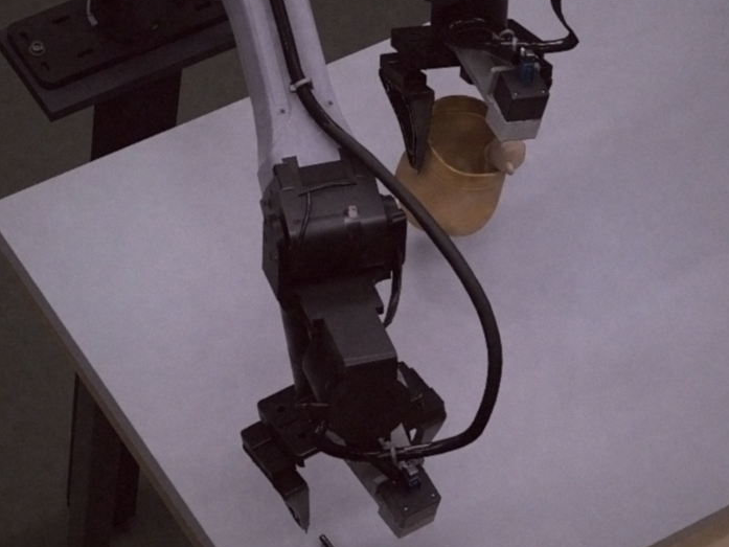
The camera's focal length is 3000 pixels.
Let me know the depth of the point at (562, 387).
Answer: 2.3 metres
Compute the depth of the point at (586, 180) in camera coordinates.
Answer: 2.4 metres
Please give distance of the point at (408, 91) from the point at (621, 177).
Answer: 0.3 metres
what depth is the point at (579, 248) at
Answer: 2.4 metres
